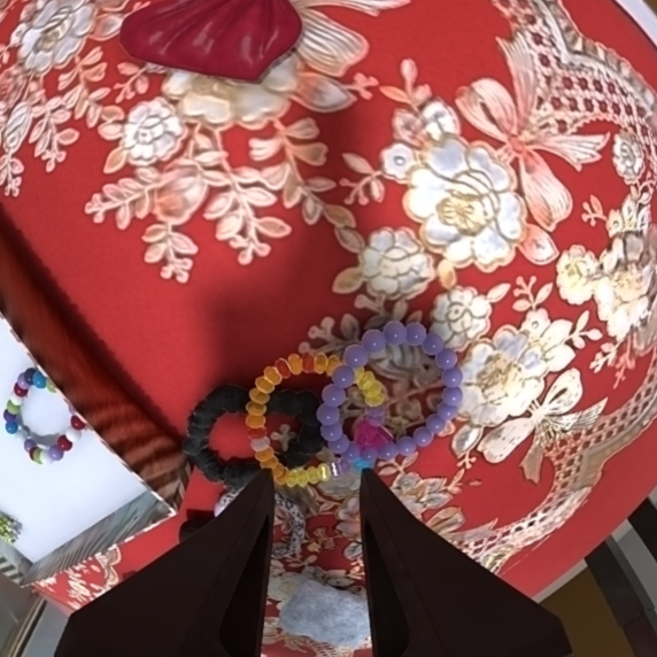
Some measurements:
Quick one: depth of the multicolour round bead bracelet near (x=40, y=453) in centimetres? Leave out the unit.
15.2

how to center the jaws on the dark red bow? left or right, up or down, how much
Report lengths in centimetres.
left: 2.8, then up: 15.1

What about the pale blue lumpy block near (x=322, y=610), within 40cm of the jaw tips? Yes or no?
yes

Which side of the fingers is the grey patterned hair tie near (x=294, y=547) on, and how far over in centimetres?
left: 1.5

